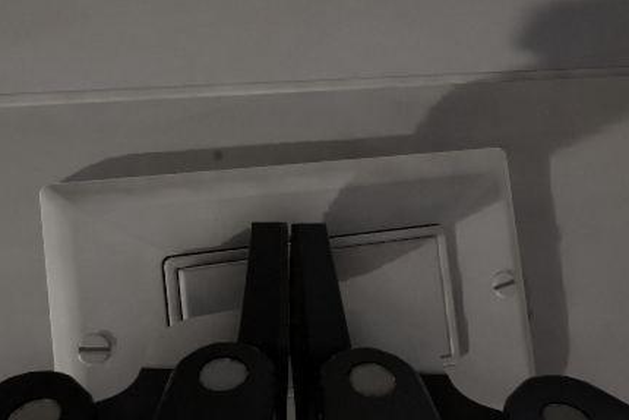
If the end effector travels 6.2 centimeters straight along where it's pointed, does it stop short of the spot at pixel (x=448, y=106)? Answer: Nope.
Which way, and how far, should the hand shift sideways to be centered on the spot at pixel (x=451, y=46) in centimetres? Number only. Positive means right. Answer: +3.6
How far off is the spot at pixel (x=451, y=46) from whoever took this picture in centimetres? Number only. Answer: 10.6
Teleop question: on the wrist feed, do I drive up or down to aim at the spot at pixel (x=448, y=106)? Answer: up
is the spot at pixel (x=448, y=106) on the gripper's right side Answer: Yep.
Need to know: does aligning with the spot at pixel (x=531, y=262) require a leftward move of the jaws? Answer: Nope.
